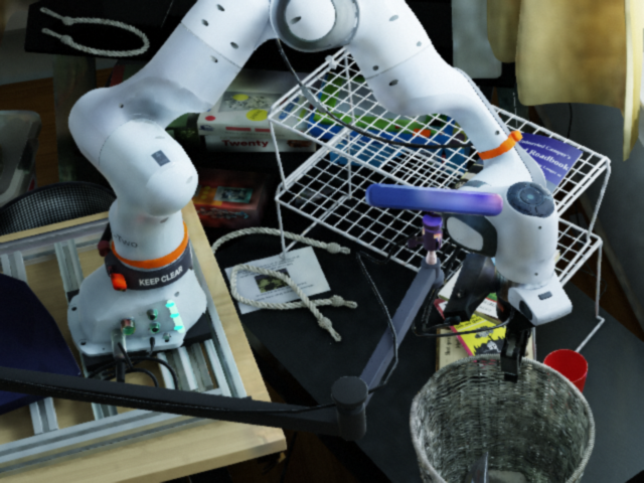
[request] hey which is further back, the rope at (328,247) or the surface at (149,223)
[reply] rope at (328,247)
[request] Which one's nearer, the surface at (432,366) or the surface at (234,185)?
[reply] surface at (432,366)
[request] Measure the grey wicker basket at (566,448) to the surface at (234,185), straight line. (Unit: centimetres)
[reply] 138
